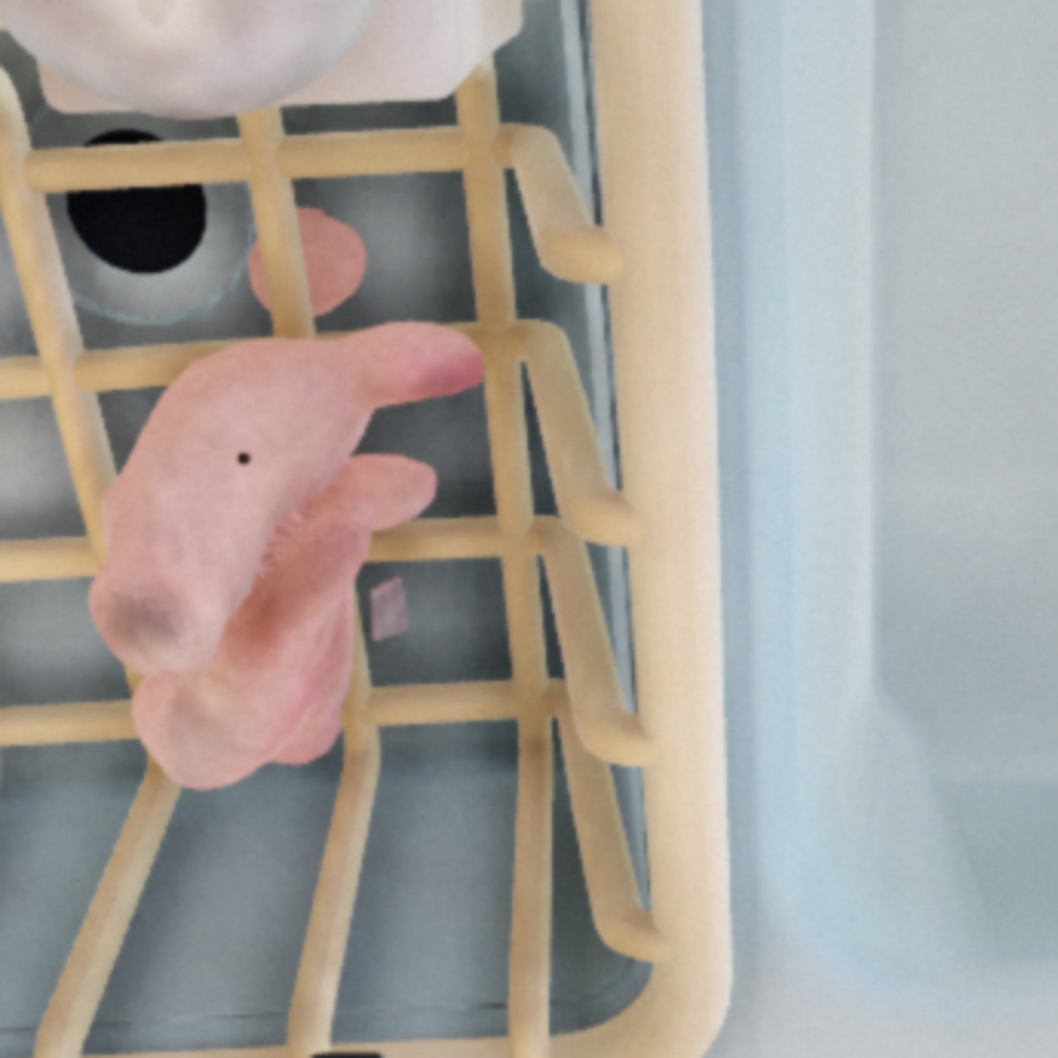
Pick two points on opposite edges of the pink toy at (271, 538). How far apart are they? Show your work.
Physical size: about 3.0 cm
Edges: (116, 476), (356, 573)
Size in pixels = sqrt((356 - 116)^2 + (573 - 476)^2) = 259 px
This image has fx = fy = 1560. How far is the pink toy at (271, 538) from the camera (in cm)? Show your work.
Distance from the camera = focal length * physical size / size in pixels = 1560 * 3.0 / 259 = 18.1 cm
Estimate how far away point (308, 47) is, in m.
0.09
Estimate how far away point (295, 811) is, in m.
0.23
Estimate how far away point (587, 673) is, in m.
0.17
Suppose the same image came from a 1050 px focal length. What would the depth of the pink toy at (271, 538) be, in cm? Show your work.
Distance from the camera = focal length * physical size / size in pixels = 1050 * 3.0 / 259 = 12.2 cm
